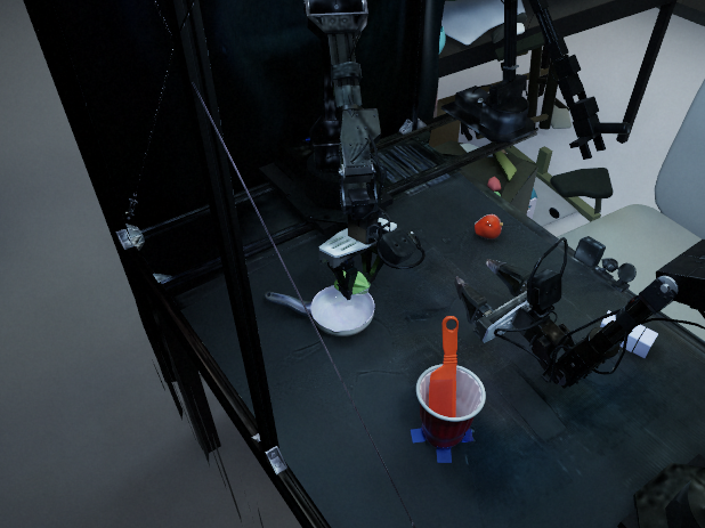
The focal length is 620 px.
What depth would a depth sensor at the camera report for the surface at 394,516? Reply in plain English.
The depth of the surface at 394,516 is 87.7 centimetres.

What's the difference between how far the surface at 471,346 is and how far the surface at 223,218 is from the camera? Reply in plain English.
The surface at 471,346 is farther from the camera than the surface at 223,218 by 49.3 centimetres.

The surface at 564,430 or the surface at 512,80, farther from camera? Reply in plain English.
From the camera's viewpoint, the farther of the surface at 564,430 and the surface at 512,80 is the surface at 512,80.

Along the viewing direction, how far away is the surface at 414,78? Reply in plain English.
Seen from the camera, the surface at 414,78 lies at a depth of 149.1 centimetres.

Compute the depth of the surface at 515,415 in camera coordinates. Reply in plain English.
The estimated depth of the surface at 515,415 from the camera is 99.6 centimetres.

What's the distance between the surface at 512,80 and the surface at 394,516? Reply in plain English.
The real-world distance between the surface at 512,80 and the surface at 394,516 is approximately 108.5 centimetres.

